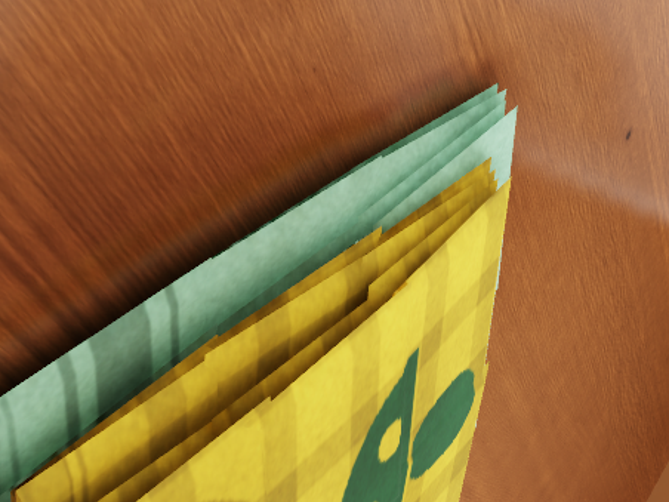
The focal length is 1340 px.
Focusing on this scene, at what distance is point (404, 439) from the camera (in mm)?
439

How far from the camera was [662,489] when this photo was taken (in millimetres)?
960

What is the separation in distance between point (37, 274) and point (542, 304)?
1.111ft

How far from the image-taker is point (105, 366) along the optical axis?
34.1 cm

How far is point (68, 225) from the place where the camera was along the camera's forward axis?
1.061 feet

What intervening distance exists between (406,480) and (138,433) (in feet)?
0.473

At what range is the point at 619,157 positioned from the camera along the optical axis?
624 mm

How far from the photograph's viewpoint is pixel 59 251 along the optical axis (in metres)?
0.324

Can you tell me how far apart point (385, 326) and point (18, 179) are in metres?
0.125

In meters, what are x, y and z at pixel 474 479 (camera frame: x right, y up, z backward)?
(0.066, -0.108, -0.632)

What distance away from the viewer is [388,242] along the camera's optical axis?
40.6 cm

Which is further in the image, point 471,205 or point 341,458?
point 471,205

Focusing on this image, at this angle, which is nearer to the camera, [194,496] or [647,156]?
[194,496]

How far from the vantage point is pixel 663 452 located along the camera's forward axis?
0.944 metres

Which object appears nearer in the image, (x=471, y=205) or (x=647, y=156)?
(x=471, y=205)

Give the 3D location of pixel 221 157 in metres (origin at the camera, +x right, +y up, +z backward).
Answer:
(-0.030, 0.025, -0.363)

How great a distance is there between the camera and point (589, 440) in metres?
0.772

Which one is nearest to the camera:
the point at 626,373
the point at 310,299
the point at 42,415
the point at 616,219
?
the point at 42,415

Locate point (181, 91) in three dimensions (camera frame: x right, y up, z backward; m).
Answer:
(-0.038, 0.040, -0.338)

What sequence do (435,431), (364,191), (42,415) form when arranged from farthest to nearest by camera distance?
(435,431) > (364,191) > (42,415)

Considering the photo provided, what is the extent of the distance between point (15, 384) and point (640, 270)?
462 millimetres

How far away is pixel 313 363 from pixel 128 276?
0.059m

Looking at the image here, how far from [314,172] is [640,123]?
10.73 inches
